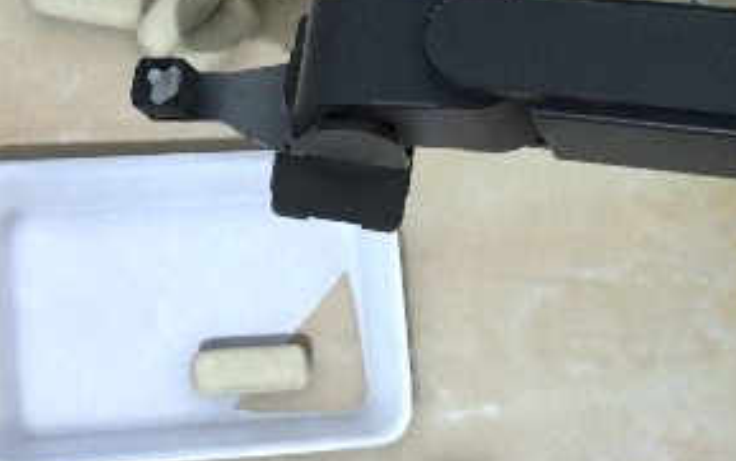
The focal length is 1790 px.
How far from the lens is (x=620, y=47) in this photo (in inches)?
29.09

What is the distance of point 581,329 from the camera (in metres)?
1.046

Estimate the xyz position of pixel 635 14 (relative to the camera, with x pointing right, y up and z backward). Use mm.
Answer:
(111, 90, -741)

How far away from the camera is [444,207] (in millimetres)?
1055

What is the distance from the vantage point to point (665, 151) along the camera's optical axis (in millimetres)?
762

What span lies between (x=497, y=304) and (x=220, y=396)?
0.555ft

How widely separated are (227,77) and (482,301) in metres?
0.239

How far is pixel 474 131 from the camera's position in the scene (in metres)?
0.788

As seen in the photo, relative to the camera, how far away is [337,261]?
1.040 meters

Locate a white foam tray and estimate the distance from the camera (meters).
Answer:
(77, 388), 1.004 meters

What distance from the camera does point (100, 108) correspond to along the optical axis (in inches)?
41.22

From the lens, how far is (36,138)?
1039 mm

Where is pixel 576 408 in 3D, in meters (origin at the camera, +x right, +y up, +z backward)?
(0.121, -0.104, -1.034)

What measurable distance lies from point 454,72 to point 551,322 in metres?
0.322

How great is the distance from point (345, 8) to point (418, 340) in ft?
0.966
